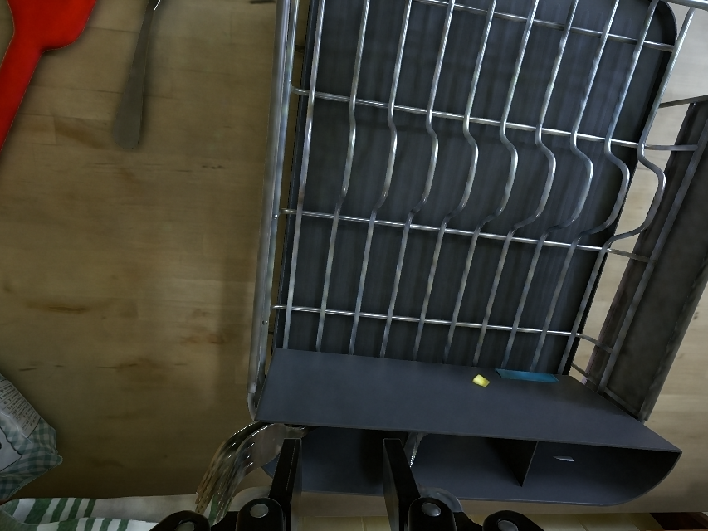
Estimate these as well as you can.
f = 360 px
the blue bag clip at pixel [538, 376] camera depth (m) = 0.35
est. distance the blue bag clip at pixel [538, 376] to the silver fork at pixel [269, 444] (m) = 0.26
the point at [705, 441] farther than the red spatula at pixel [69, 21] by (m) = 0.22
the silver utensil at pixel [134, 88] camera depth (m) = 0.28
